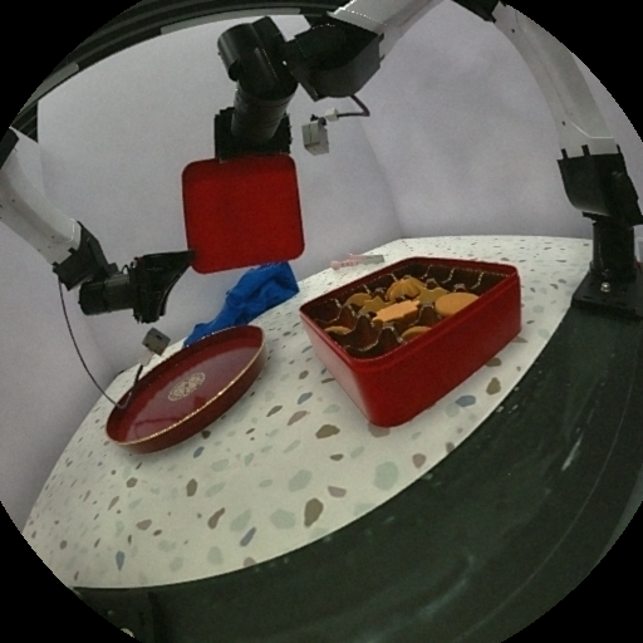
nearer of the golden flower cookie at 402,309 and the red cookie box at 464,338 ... red cookie box
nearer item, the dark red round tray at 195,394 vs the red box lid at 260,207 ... dark red round tray
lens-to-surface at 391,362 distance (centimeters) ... 14.6
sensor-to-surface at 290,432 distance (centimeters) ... 19.8
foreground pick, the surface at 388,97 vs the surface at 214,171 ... surface at 214,171
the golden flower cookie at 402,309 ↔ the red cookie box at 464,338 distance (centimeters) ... 6.6
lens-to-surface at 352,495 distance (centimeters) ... 12.6
